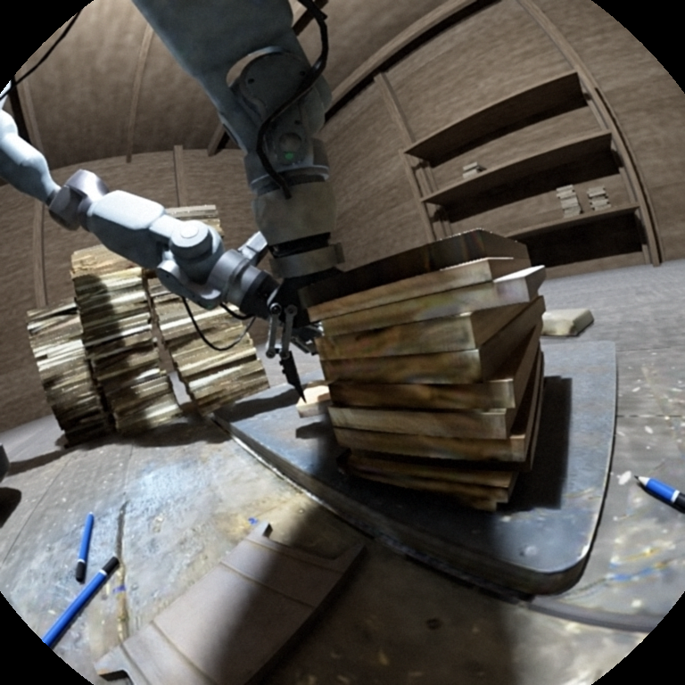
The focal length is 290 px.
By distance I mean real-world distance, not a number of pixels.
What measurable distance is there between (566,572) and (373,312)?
14.9 centimetres

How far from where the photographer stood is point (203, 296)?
34.8 centimetres

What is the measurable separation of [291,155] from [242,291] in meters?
0.222

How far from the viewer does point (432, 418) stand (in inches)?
5.06

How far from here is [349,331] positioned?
6.02 inches

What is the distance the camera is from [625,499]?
3.58 inches

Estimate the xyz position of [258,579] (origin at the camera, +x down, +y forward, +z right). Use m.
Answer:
(0.136, 0.124, -0.049)

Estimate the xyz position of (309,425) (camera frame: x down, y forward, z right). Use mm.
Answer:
(92, 317, -36)

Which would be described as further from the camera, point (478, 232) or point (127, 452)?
point (127, 452)

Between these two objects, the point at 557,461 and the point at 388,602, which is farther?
the point at 557,461

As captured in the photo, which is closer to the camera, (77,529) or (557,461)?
(557,461)

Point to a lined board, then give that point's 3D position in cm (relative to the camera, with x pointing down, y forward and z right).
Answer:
(243, 648), at (14.1, 7.5, -4.6)

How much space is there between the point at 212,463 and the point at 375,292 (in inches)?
12.38

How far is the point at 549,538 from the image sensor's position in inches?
3.32

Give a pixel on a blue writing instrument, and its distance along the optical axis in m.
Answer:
[643, 480], 0.089 m

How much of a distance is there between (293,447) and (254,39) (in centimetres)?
36.1

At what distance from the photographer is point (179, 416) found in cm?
59.8

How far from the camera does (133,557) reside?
14.8 cm

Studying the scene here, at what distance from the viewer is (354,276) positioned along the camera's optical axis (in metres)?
0.147
